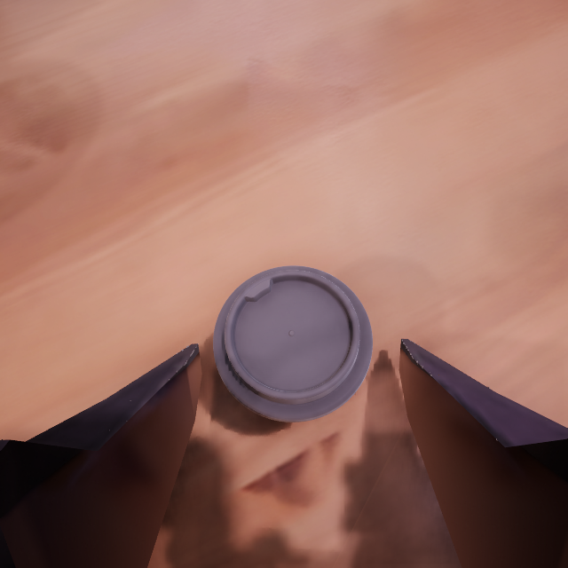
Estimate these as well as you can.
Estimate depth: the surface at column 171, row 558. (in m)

0.123 m

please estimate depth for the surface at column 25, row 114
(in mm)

189 mm

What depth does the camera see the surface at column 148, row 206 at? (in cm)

16.9 cm

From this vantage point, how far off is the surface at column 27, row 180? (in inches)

6.9 in

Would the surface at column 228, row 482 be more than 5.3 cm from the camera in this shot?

Yes

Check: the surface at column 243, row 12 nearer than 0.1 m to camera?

No

